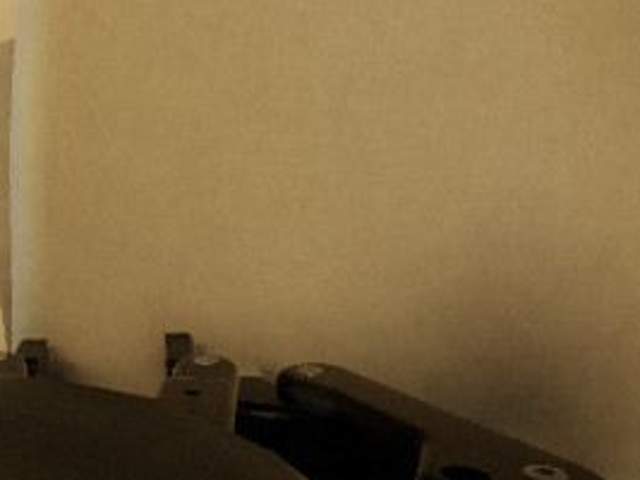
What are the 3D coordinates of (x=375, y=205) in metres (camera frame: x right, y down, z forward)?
(0.012, -0.008, 0.187)

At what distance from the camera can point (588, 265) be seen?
203 millimetres

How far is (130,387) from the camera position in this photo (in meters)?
0.171

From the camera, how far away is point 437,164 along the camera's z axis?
19.0cm

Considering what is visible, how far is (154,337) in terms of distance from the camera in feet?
0.560

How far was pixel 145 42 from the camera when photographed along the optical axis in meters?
0.159

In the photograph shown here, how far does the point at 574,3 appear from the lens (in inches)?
7.77

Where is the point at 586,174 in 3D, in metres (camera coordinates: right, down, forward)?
(0.061, -0.016, 0.201)

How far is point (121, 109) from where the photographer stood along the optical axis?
158mm

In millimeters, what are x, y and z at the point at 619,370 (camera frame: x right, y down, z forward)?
(70, 31, 210)

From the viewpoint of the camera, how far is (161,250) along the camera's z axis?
0.551 ft

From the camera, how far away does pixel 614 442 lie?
0.700ft
